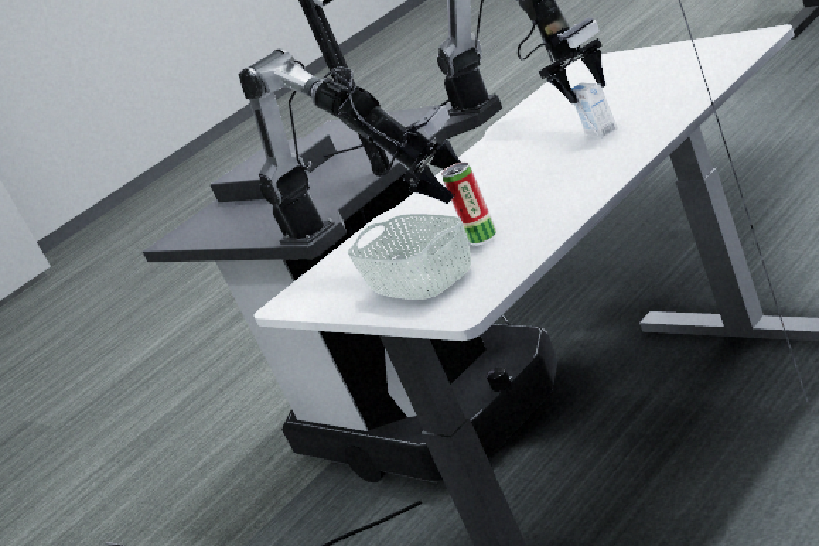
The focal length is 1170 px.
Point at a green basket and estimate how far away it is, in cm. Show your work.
Location: (371, 273)
Opposite edges: (360, 274), (466, 239)
Size in the image = sqrt((466 - 360)**2 + (274 - 239)**2) = 112 px
Physical size ~ 20.6 cm
Distance from the camera = focal length * physical size / size in the image = 1170 * 20.6 / 112 = 215.2 cm
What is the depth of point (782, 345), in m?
2.831
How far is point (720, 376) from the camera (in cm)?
282.1
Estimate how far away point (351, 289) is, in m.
2.197
